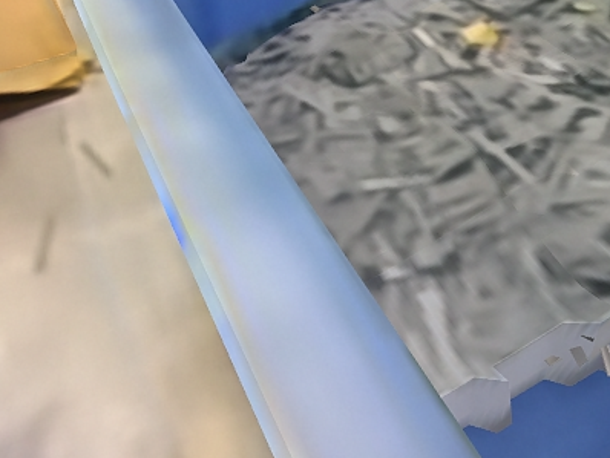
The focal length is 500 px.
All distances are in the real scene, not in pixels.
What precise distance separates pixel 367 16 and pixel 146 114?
134 mm

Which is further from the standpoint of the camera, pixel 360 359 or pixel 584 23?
pixel 584 23

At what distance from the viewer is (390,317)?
0.127m

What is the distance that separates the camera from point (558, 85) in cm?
14.8

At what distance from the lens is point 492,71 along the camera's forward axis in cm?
15.6

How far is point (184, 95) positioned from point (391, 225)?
0.072m

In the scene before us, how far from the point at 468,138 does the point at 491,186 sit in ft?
0.056

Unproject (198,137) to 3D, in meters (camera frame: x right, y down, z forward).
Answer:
(-0.016, -0.014, 0.080)

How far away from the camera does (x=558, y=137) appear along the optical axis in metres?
0.136

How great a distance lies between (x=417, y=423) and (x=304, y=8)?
203 mm

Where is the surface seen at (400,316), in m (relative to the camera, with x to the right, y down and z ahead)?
(0.025, 0.022, 0.127)

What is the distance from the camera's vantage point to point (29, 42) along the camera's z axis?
23.3 centimetres

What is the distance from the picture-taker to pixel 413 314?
0.126m

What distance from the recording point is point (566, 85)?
0.482 feet

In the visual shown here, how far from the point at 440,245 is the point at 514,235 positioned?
0.065ft

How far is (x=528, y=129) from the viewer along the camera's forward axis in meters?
0.140

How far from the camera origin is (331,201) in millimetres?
147

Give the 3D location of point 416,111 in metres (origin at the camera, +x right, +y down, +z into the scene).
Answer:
(0.036, -0.038, 0.154)

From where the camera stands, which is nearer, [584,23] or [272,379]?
[272,379]
